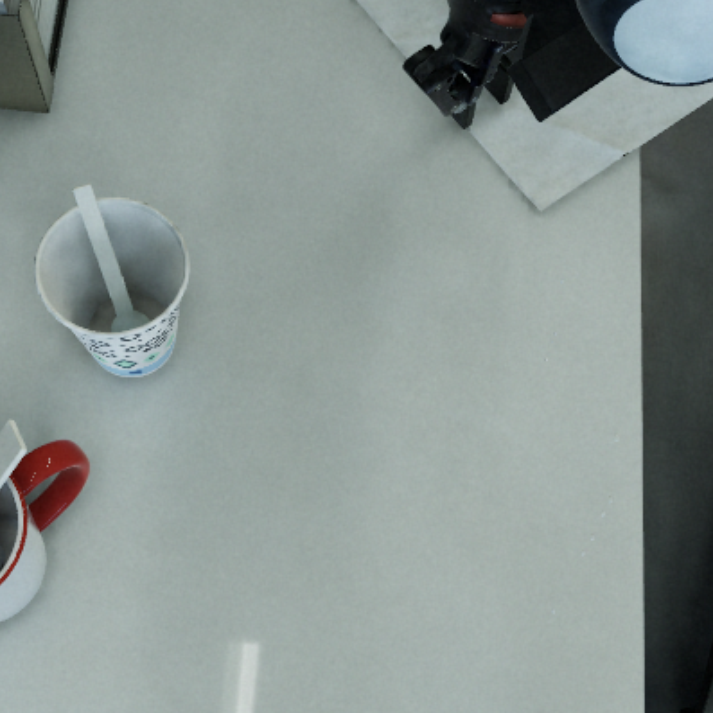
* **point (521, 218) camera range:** 839 mm
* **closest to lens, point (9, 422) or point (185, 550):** point (9, 422)
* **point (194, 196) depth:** 825 mm
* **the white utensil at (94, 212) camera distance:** 690 mm
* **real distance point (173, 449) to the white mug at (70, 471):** 79 mm
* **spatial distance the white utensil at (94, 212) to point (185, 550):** 217 mm
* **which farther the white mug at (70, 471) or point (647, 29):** the white mug at (70, 471)
